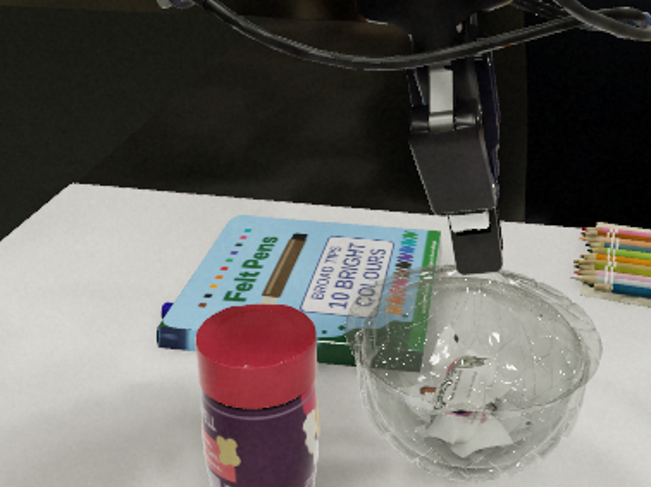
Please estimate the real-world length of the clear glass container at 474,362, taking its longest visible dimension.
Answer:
It measures roughly 124 mm.
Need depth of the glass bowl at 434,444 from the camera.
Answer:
Somewhere near 442 mm.
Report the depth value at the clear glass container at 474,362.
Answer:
The camera is 414 mm from the clear glass container at 474,362.
